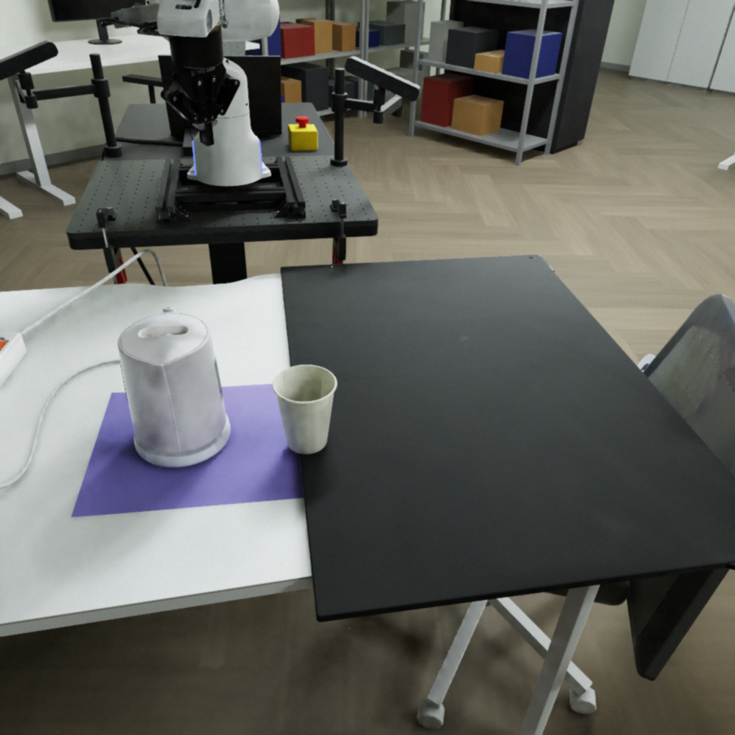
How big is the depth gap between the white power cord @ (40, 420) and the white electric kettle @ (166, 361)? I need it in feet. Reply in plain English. The depth of the white power cord @ (40, 420) minus the depth of the white electric kettle @ (166, 361) comes out to 0.5 feet.
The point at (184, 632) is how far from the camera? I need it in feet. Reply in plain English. From where the picture was taken, the point at (184, 632) is about 4.8 feet away.
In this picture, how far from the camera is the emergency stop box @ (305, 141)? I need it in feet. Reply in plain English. The estimated depth of the emergency stop box @ (305, 141) from the camera is 6.0 feet.
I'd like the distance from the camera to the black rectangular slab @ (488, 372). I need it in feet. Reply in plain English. The black rectangular slab @ (488, 372) lies at roughly 3.6 feet from the camera.
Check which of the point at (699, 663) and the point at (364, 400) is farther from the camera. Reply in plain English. Between the point at (699, 663) and the point at (364, 400), the object deeper in the scene is the point at (699, 663).
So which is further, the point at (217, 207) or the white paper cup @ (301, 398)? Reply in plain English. Between the point at (217, 207) and the white paper cup @ (301, 398), the one lying at greater depth is the point at (217, 207).
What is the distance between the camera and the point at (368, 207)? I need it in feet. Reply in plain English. In this image, the depth of the point at (368, 207) is roughly 4.8 feet.
